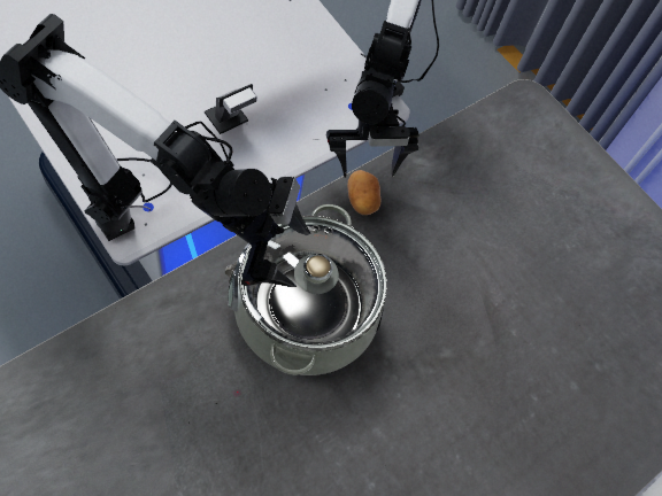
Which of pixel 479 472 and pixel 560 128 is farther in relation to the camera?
pixel 560 128

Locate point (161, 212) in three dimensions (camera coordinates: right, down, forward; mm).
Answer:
(-308, -64, 1372)

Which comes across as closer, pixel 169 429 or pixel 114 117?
pixel 114 117

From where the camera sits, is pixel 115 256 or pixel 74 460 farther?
pixel 115 256

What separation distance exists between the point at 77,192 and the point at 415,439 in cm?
73.9

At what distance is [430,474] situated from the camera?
1.212 meters

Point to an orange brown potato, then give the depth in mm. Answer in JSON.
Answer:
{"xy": [358, 180], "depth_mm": 1399}

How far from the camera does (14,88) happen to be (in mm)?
1018

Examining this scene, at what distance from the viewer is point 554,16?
2398 mm

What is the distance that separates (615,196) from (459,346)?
0.494 m

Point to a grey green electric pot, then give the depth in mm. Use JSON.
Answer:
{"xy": [281, 351], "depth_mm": 1168}

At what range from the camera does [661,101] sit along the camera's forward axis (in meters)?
2.212

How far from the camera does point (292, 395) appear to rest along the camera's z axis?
1248mm

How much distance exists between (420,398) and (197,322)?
402 millimetres

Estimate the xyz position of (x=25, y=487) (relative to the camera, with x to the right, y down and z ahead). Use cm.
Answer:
(-45.6, 35.8, 113.5)

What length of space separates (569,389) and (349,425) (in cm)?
39.9

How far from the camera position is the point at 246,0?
1622 millimetres

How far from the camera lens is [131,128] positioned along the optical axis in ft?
3.179

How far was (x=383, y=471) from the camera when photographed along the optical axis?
1206 millimetres
